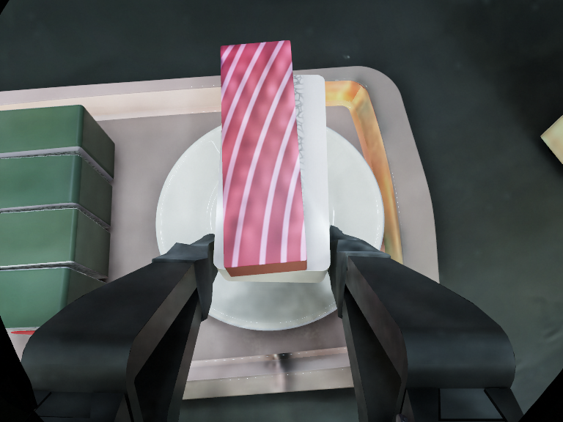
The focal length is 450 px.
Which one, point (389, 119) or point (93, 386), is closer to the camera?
point (93, 386)

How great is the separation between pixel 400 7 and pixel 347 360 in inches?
7.35

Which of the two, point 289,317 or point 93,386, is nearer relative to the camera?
point 93,386

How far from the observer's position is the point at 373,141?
213 millimetres

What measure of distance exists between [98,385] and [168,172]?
0.142 metres

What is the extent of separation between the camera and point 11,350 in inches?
0.59

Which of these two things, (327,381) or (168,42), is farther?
(168,42)

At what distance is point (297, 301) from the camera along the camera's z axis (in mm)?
187

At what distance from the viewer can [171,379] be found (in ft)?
0.390

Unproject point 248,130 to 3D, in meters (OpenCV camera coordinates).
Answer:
(-0.010, -0.025, 0.140)

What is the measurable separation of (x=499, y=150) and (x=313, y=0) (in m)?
0.127

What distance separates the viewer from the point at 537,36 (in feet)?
0.783

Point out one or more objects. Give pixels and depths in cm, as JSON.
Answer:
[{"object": "toy tuna slice", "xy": [258, 220], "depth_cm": 13.1}]

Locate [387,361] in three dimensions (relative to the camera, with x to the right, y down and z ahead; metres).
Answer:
(0.029, 0.041, 0.122)

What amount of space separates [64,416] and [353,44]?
0.709 ft

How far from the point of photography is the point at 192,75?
0.235 metres

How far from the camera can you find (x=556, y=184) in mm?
212

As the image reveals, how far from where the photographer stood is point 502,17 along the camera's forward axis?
243mm
